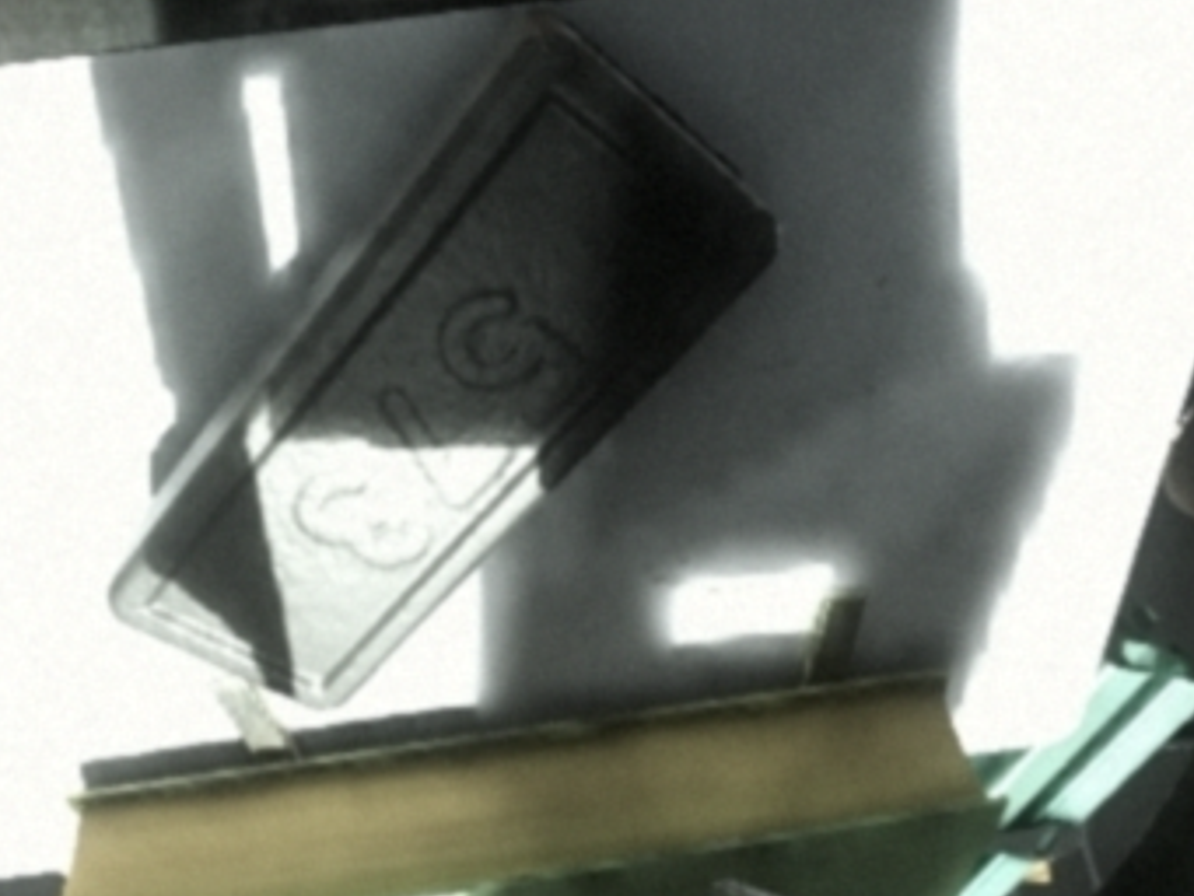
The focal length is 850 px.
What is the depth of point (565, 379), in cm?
13.4
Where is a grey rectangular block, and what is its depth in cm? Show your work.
Position in the image: (337, 516)
Edge pixels: (307, 294), (559, 482)
Apparent size = √((559 − 307)² + (482 − 294)²) = 314 px
Physical size ≈ 5.1 cm
Depth = focal length × physical size / apparent size = 850 × 5.1 / 314 = 13.8 cm
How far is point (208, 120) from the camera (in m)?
0.138
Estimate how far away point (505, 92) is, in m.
0.112
